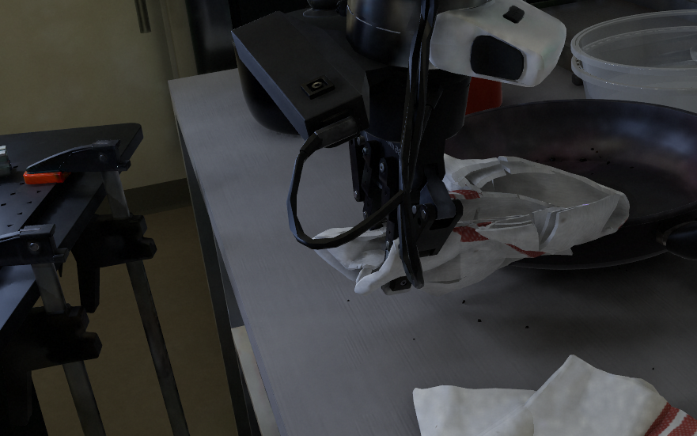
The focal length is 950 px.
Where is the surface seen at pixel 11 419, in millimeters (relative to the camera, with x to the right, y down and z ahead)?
(-295, 176, 836)

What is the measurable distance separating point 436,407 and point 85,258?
522 mm

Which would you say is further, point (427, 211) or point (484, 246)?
point (484, 246)

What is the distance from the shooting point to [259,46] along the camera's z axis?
568 mm

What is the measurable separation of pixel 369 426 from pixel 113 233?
452 mm

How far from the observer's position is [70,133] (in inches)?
44.25

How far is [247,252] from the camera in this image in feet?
2.882

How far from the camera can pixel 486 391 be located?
59.5cm

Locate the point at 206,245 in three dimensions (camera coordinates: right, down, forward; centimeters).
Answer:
(-22.9, 4.5, 154.4)

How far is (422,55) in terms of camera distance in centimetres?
50.0

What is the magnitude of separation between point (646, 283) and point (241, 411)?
1066 millimetres

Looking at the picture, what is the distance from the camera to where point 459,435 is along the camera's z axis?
22.29 inches

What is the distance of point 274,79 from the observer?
53.4 centimetres

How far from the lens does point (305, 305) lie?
77.4cm

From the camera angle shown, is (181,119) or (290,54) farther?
(181,119)

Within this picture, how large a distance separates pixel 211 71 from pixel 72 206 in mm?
690

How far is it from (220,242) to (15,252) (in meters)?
0.225

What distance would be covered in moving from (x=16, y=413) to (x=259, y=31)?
1.463ft

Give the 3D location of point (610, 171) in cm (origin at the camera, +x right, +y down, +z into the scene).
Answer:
(25.9, -4.6, 93.8)

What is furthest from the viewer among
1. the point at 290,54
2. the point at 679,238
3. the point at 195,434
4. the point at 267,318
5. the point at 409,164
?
the point at 195,434

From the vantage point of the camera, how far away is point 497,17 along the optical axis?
1.769 feet

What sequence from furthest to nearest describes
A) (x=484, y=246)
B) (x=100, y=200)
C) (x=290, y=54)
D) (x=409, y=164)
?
(x=100, y=200), (x=484, y=246), (x=290, y=54), (x=409, y=164)

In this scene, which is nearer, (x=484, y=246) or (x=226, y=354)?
(x=484, y=246)
